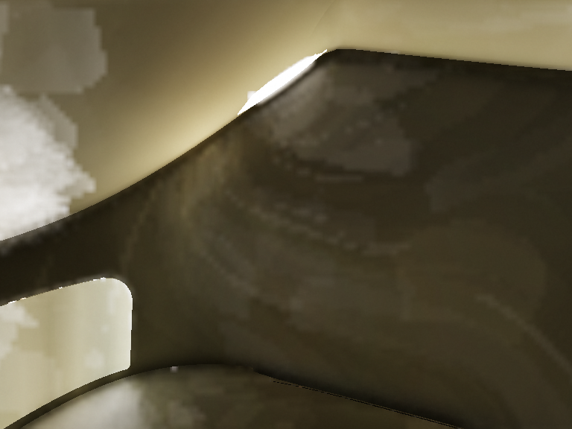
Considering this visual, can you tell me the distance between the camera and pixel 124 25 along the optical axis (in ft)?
0.238

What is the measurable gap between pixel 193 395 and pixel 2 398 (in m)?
0.076

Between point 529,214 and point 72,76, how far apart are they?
0.170m

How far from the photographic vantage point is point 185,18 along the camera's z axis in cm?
8.2

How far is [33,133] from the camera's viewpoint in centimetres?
8.5

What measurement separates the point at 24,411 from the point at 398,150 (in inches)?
7.31

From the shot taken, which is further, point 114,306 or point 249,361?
point 249,361

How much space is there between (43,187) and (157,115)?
39mm

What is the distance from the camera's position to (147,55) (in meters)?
0.085

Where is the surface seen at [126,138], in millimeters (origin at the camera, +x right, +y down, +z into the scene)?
(-49, -23, 118)

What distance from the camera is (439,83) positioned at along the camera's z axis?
0.554ft

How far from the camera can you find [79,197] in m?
0.138

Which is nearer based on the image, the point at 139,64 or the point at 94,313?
the point at 139,64

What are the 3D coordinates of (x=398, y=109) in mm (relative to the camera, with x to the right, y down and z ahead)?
(49, -46, 174)

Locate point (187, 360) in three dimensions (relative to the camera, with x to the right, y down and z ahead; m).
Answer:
(-0.052, 0.076, 0.203)

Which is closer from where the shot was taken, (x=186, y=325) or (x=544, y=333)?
(x=544, y=333)

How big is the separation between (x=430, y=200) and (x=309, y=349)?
9.6 centimetres

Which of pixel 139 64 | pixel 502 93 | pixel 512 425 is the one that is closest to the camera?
pixel 139 64

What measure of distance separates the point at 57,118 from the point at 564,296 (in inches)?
7.55

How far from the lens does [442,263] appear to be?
17.9 cm

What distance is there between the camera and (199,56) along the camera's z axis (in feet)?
0.328

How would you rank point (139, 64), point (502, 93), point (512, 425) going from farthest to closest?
1. point (512, 425)
2. point (502, 93)
3. point (139, 64)

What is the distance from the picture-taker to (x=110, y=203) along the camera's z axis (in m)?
0.164
